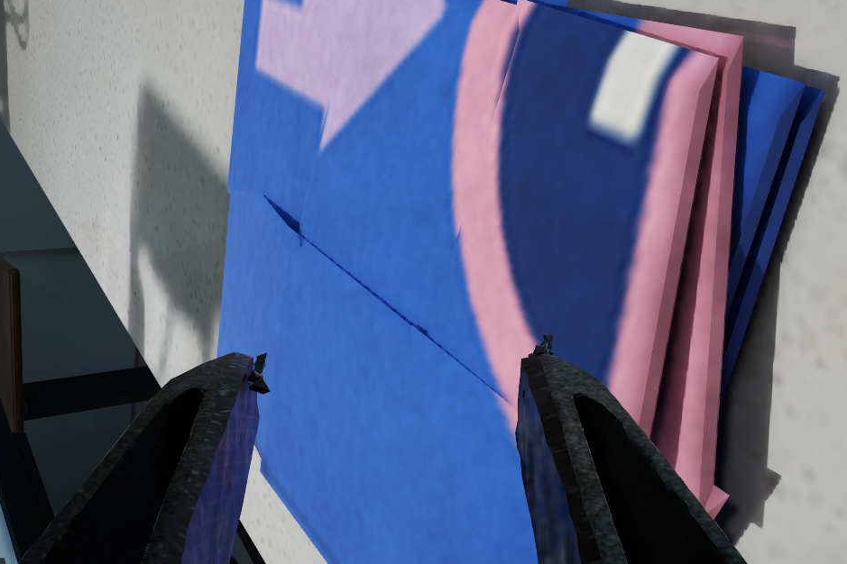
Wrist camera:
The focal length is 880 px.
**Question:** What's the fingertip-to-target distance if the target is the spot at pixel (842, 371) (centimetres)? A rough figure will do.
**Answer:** 9

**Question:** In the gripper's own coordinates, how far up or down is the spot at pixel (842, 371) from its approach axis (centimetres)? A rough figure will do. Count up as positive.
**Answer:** -2

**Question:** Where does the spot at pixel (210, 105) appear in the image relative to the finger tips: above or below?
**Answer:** above

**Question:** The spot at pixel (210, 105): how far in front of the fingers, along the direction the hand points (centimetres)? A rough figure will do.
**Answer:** 28

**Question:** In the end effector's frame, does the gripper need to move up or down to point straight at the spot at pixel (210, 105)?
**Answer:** down

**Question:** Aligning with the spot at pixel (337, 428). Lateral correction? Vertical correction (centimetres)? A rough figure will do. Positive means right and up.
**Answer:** [-1, -9]

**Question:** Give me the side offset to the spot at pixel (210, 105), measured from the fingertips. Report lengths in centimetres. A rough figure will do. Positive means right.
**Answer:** -7

